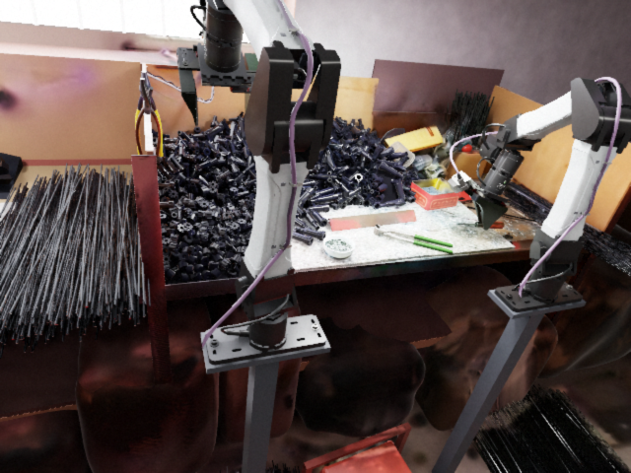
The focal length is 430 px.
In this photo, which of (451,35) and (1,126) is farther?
(451,35)

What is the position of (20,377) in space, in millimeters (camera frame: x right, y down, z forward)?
(-771, 369, 1111)

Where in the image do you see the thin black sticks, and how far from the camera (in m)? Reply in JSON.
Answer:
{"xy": [470, 124], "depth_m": 1.540}

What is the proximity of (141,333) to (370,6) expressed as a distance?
1138 mm

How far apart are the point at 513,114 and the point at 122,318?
1.42 metres

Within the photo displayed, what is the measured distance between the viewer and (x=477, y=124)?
1.55 metres

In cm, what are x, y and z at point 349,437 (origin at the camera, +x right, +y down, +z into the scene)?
(11.0, 65.1, 138.1)

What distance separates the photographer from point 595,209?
1233 mm

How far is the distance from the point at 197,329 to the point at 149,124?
1.760 feet

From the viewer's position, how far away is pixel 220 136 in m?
1.25

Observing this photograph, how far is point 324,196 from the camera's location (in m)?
1.16

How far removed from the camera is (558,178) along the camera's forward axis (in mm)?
1344

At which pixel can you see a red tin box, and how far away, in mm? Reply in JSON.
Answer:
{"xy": [443, 198], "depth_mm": 1249}

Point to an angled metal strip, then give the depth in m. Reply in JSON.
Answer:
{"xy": [409, 214], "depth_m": 1.177}

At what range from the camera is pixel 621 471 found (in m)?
1.38

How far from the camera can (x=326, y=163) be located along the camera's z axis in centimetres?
123.0

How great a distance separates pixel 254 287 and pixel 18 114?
0.94 meters

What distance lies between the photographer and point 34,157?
120.0 cm

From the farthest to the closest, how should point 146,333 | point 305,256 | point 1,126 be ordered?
point 1,126 → point 146,333 → point 305,256

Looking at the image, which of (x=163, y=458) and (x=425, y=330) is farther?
(x=425, y=330)
